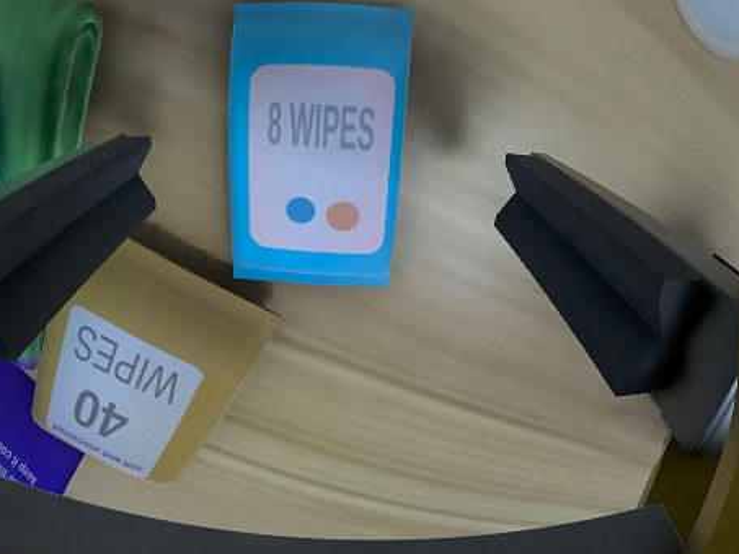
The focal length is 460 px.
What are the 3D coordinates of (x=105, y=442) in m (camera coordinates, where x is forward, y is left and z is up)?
(0.170, 0.112, -0.076)

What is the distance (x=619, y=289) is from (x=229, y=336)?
12.5cm

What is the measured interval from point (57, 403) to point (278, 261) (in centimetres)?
11.9

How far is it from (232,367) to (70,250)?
0.287 feet

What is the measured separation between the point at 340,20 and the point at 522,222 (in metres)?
0.075

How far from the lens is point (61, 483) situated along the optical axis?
0.631ft

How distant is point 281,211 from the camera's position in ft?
0.446

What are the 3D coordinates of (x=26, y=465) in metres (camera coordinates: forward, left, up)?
(0.174, 0.168, -0.102)

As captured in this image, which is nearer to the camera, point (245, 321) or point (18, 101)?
point (18, 101)

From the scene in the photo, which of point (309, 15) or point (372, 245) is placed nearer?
point (309, 15)

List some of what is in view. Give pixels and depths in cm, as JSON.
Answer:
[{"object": "gold pack", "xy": [142, 334], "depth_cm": 14.3}, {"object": "light blue pack", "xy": [338, 101], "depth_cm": 12.1}]

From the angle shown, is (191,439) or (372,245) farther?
(191,439)

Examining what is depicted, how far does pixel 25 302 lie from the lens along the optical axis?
0.059 meters

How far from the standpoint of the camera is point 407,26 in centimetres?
12.0

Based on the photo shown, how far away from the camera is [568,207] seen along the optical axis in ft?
0.265

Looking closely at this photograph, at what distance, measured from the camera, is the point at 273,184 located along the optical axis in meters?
0.132

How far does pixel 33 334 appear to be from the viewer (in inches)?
2.34

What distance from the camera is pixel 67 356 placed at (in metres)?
0.147
